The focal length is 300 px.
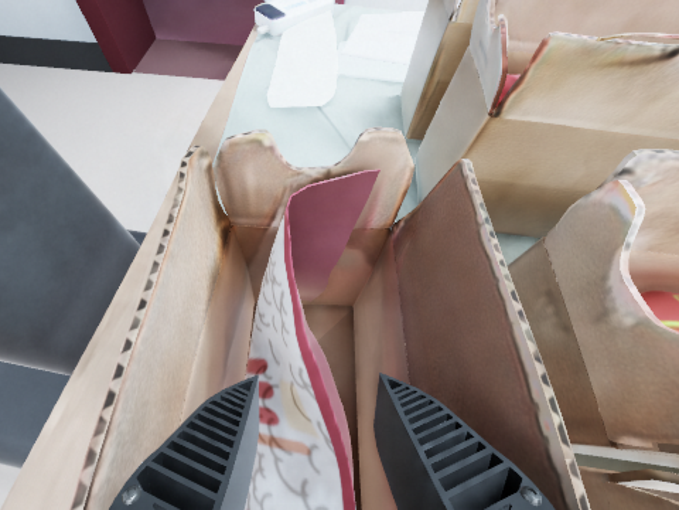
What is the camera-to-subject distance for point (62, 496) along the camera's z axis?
199 millimetres

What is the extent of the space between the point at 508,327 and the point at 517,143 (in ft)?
0.70

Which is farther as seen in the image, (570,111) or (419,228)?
(570,111)

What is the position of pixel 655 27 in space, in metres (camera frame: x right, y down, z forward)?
(0.256, -0.188, 0.289)

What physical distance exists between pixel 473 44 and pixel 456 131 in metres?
0.07

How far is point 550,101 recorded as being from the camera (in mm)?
233

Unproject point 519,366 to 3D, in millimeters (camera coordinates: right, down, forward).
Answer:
(53, 33, 99)

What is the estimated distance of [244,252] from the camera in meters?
0.20

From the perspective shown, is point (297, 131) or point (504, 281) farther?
point (297, 131)

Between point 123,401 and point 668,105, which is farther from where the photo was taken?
point 668,105

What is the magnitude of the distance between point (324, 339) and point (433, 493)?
8.39 inches

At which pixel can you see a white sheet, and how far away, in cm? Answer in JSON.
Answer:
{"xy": [311, 74], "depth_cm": 48.1}

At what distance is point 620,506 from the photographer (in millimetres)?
125

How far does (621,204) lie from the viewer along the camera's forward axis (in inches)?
5.61

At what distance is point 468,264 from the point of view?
0.416 ft

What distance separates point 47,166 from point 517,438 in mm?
349

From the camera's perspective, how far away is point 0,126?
0.18 metres

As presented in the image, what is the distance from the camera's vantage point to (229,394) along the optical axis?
9.2cm
